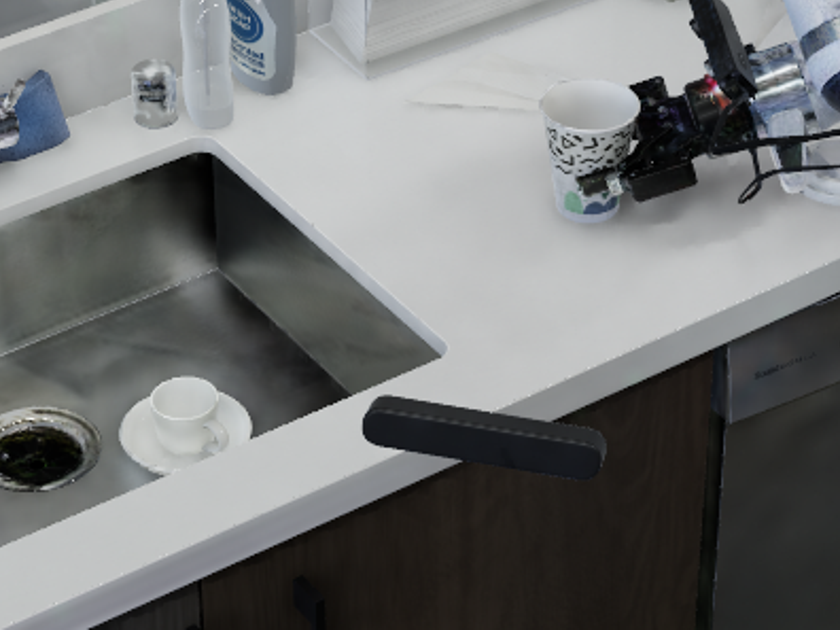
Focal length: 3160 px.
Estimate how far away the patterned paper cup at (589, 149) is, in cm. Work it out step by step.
Real size ≈ 13.3 cm
Endpoints: (589, 76), (589, 222)
Size in pixels = 222 - 76 = 146 px
Distance = focal length * real size / size in pixels = 3160 * 13.3 / 146 = 287.9 cm
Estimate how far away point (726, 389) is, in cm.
286.0
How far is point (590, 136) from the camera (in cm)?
282.0
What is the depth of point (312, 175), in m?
2.963
